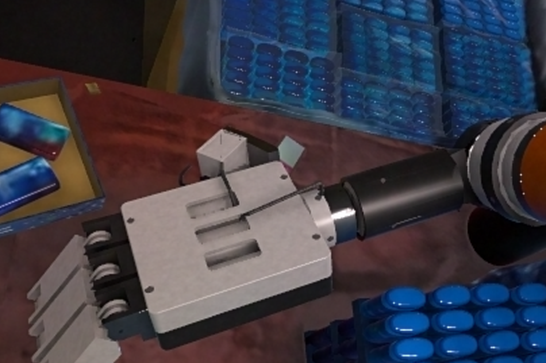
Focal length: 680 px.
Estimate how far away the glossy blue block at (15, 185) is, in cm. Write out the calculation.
Physical size ≈ 3.6 cm
Opposite edges: (8, 168), (25, 205)
Size in pixels = √((25 − 8)² + (205 − 168)²) = 41 px
Depth = focal length × physical size ÷ size in pixels = 680 × 3.6 ÷ 41 = 59.7 cm
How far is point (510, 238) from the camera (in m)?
0.758
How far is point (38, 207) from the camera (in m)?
0.621
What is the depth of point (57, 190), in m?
0.633
